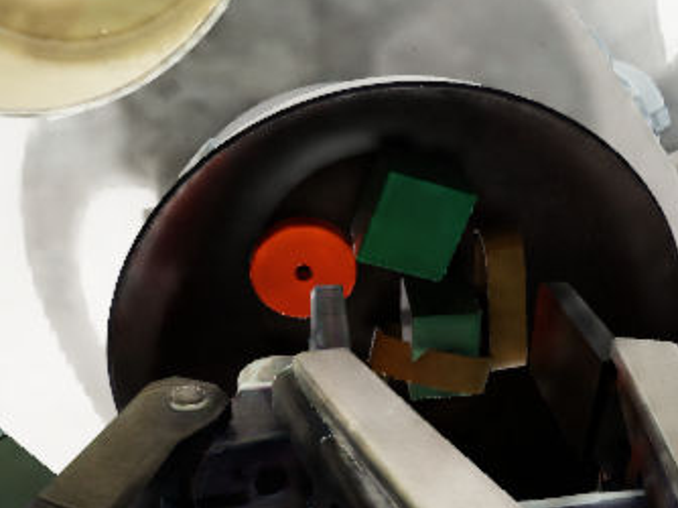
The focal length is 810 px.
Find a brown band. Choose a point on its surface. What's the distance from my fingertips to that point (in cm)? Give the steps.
Where the fingertips would meet: at (438, 324), depth ≈ 17.0 cm
Brown band: at (476, 370), depth ≈ 26.2 cm
Ahead = object depth - fingertip depth = 26.2 - 17.0 = 9.2 cm
Right of the fingertips ≈ 2.6 cm
Down from the fingertips ≈ 2.8 cm
Distance = sqrt(ahead^2 + right^2 + down^2) = sqrt(9.2^2 + 2.6^2 + 2.8^2) = 10.0 cm
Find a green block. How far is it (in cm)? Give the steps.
Pixel: (392, 228)
Edge pixels: (392, 269), (433, 158)
Size in pixels = sqrt((433 - 392)^2 + (269 - 158)^2) = 118 px
Real size ≈ 3.8 cm
Depth = focal length * real size / size in pixels = 810 * 3.8 / 118 = 26.1 cm
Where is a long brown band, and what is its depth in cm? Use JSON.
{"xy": [506, 322], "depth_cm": 26.8}
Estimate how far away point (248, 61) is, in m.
0.28
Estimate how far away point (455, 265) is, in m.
0.28
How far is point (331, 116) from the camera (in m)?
0.25
